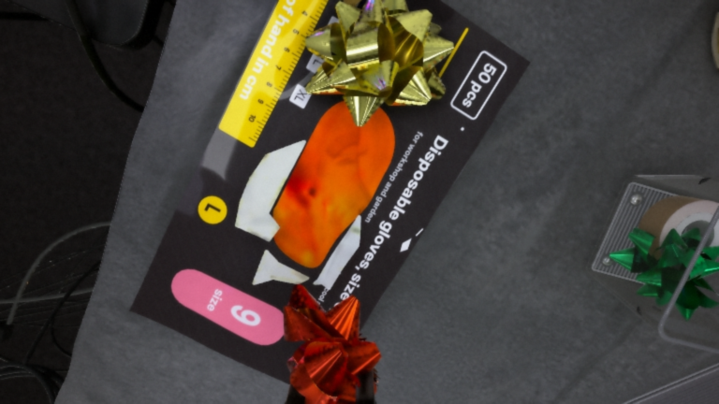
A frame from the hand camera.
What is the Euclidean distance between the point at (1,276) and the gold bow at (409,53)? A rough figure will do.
~1.45 meters.
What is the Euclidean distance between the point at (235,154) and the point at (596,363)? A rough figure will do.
~0.34 meters.
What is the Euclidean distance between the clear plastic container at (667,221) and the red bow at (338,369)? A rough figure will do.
~0.22 meters.
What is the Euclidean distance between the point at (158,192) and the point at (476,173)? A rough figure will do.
~0.24 meters.
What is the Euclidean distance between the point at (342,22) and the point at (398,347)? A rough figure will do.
~0.24 meters.
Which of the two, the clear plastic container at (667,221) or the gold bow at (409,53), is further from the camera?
The clear plastic container.
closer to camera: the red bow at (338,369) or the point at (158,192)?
The red bow at (338,369).
